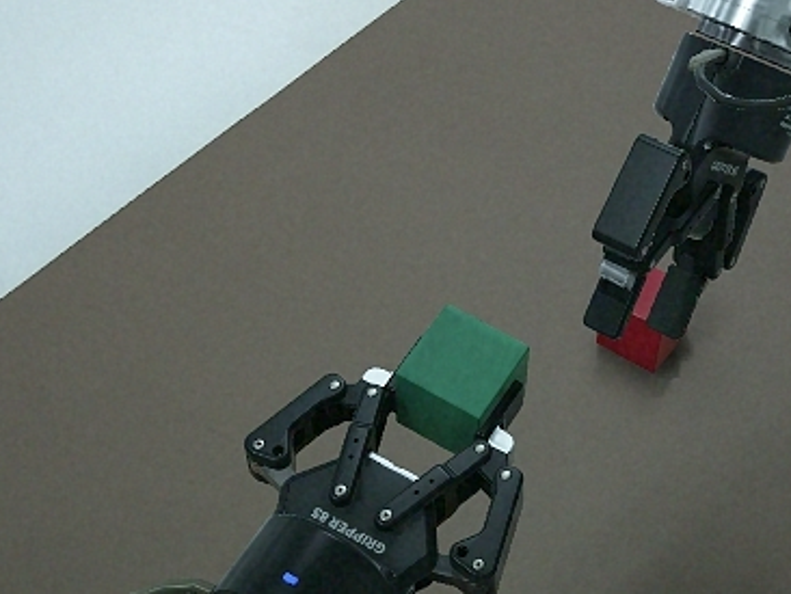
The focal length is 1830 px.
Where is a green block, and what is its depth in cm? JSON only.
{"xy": [439, 392], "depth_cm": 87.8}
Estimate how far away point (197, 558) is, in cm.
115.2
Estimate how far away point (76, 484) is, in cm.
118.7
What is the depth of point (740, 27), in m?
0.925
